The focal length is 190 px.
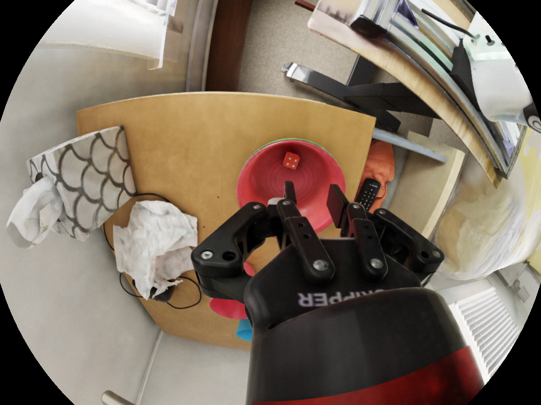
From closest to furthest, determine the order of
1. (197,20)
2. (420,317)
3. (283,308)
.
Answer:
1. (420,317)
2. (283,308)
3. (197,20)

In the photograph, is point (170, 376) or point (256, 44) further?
point (256, 44)

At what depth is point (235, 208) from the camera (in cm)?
27.6

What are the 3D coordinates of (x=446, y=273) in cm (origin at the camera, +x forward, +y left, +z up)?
(60.2, -82.2, -33.5)

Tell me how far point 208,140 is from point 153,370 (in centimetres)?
88.2

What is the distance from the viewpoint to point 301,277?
0.07 meters

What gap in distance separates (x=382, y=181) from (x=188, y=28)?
89.8cm

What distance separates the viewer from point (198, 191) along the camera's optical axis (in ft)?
0.87

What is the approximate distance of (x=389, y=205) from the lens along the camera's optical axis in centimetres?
52.2

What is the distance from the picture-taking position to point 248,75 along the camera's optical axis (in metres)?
0.78

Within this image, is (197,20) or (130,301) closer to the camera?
(130,301)

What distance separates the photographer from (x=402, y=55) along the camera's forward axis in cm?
17.0

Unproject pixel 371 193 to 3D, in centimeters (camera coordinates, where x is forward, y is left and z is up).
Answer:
(46.3, -26.6, 2.3)

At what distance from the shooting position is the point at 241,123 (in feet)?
0.71

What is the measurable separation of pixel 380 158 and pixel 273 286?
0.47 m

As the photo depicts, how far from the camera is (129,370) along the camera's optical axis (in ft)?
1.17

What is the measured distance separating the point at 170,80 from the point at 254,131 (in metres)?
0.60
